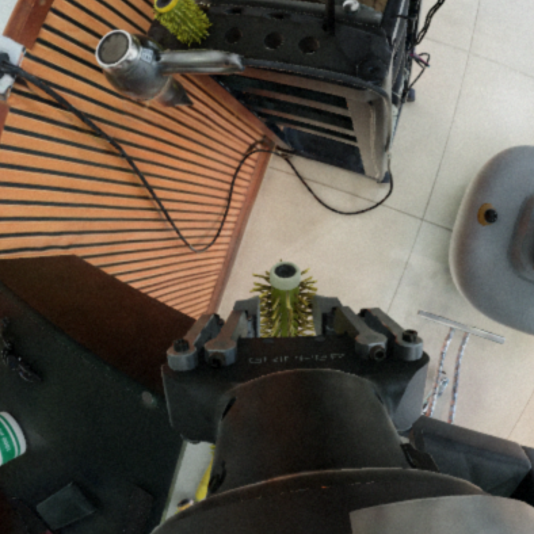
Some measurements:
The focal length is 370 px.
the grey curling iron @ (x=313, y=10) left/right of gripper: Right.
the grey curling iron @ (x=313, y=10) z distance from camera: 42.7 cm.
the grey curling iron @ (x=313, y=10) offset above or below gripper aim (wrist camera): Up by 31.2 cm.
